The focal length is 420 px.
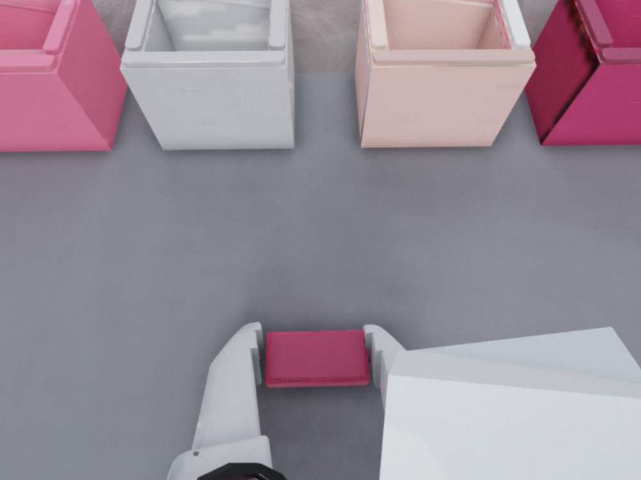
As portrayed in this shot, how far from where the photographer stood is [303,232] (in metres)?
0.179

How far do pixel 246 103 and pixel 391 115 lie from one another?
0.201 ft

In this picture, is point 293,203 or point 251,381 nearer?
point 251,381

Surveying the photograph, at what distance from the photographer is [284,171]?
0.631 ft

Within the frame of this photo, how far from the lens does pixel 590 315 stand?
163 millimetres

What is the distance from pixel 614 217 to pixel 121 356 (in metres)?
0.209

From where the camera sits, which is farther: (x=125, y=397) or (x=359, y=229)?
(x=359, y=229)

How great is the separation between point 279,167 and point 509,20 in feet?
0.362

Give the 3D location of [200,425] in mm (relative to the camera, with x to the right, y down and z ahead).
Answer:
(-27, 42, 96)

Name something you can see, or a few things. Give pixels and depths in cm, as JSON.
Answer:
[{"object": "small red brick", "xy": [292, 352], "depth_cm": 13.2}]

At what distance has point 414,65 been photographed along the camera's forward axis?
0.512 feet

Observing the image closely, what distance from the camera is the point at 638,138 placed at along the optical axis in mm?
194

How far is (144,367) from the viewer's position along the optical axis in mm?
155

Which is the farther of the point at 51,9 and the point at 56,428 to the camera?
the point at 51,9

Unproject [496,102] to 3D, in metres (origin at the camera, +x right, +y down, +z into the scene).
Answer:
(0.073, -0.057, 0.173)

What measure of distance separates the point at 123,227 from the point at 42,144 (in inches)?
2.36

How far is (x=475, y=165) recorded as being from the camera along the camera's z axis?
0.635 feet

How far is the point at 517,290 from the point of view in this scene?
167 mm
